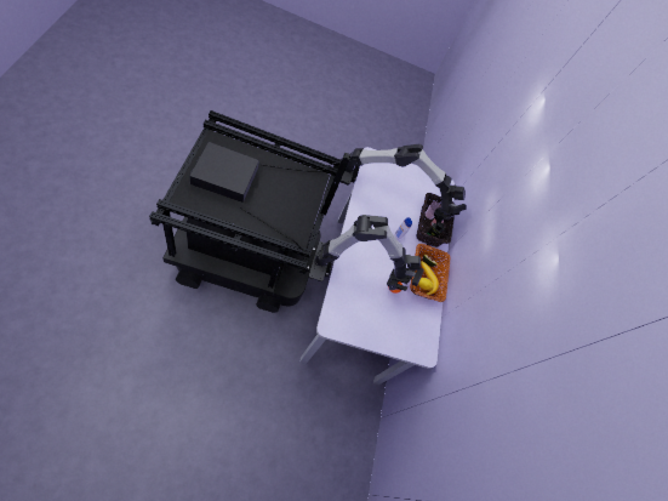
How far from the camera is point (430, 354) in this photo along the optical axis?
77.93 inches

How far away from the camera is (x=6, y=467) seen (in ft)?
6.649

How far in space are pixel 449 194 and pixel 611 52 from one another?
35.93 inches

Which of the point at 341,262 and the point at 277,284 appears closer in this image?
the point at 341,262

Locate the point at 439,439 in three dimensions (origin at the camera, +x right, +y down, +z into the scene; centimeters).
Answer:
(44.5, 79.1, 171.7)

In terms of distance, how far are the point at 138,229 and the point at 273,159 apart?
1.051 metres

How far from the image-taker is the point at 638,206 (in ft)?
3.487

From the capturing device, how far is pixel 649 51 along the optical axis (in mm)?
1212

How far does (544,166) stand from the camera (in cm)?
158.6

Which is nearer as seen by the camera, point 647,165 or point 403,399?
point 647,165

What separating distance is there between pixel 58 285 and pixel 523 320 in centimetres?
240.8

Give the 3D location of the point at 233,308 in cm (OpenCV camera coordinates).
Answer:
(-60.5, 35.6, 261.3)

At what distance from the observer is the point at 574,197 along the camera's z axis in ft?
4.417

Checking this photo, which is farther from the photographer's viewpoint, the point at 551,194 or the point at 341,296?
the point at 341,296

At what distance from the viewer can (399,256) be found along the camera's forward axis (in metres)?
1.789

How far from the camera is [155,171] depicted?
2.920 m

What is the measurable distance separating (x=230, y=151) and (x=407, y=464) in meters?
1.735
